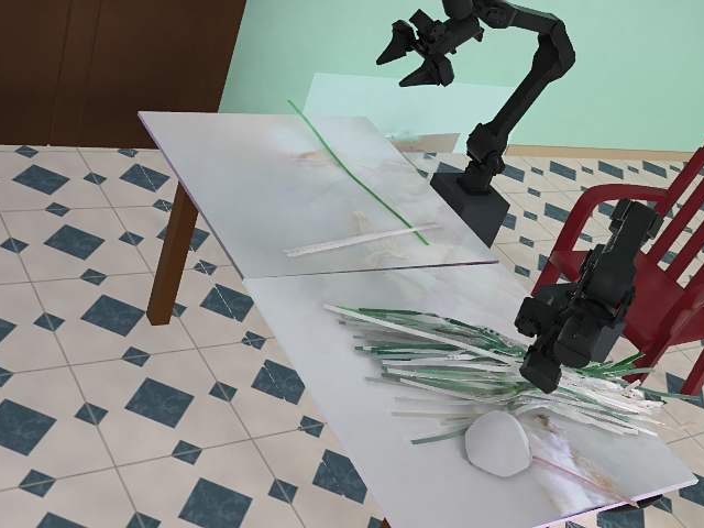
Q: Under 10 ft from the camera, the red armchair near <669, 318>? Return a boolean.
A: True
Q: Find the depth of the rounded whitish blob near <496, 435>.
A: About 4.9 ft.
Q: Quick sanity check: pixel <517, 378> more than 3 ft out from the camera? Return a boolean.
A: True
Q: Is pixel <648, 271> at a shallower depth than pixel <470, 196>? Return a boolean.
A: False
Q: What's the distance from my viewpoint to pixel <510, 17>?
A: Approximately 6.3 ft.
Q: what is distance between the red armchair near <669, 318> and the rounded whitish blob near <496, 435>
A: Straight line: 3.5 ft.
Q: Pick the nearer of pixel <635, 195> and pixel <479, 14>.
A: pixel <479, 14>
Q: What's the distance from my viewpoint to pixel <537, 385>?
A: Maybe 4.9 ft.
